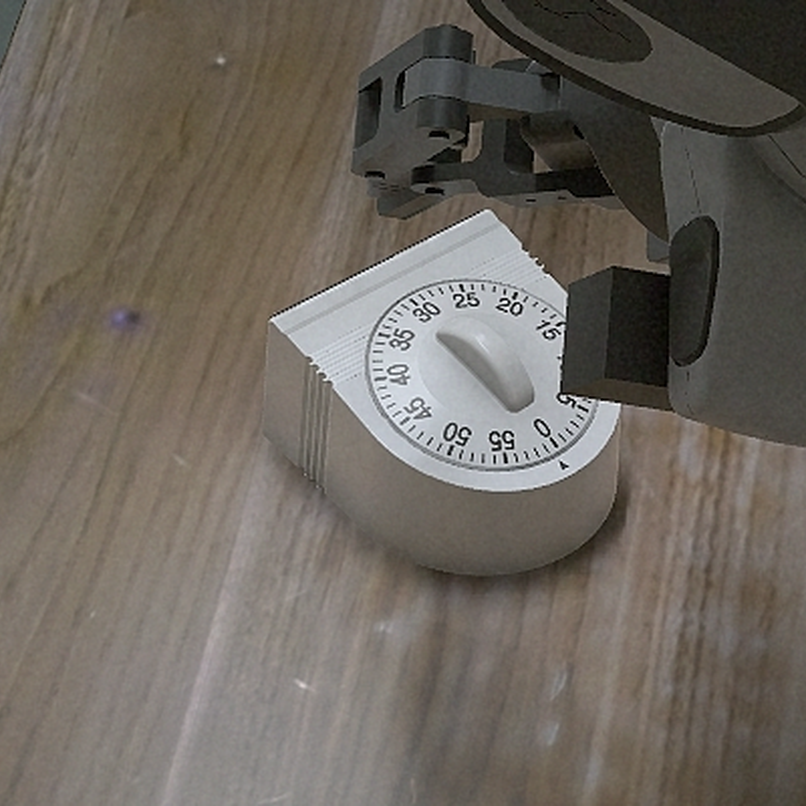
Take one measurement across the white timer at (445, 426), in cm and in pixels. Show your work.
True size ≈ 9.5 cm
Opposite edges: (366, 268), (518, 572)
Size in pixels = √((518 − 366)² + (572 − 268)²) = 340 px
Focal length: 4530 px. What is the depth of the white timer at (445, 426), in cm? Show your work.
Distance = focal length × true size ÷ size in pixels = 4530 × 9.5 ÷ 340 = 126.6 cm
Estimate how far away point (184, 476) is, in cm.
125.6
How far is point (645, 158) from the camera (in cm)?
101.5
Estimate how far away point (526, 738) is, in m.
1.20
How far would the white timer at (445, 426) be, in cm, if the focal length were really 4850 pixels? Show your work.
Distance = focal length × true size ÷ size in pixels = 4850 × 9.5 ÷ 340 = 135.5 cm
